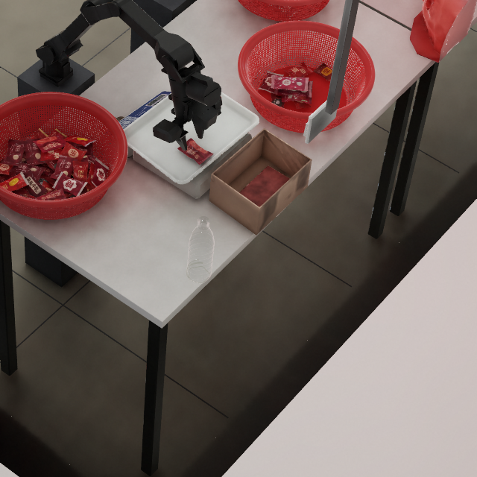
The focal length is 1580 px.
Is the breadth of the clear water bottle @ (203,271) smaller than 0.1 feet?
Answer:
Nope.
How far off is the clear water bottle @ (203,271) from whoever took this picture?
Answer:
12 feet.
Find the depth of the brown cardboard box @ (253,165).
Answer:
13 feet.
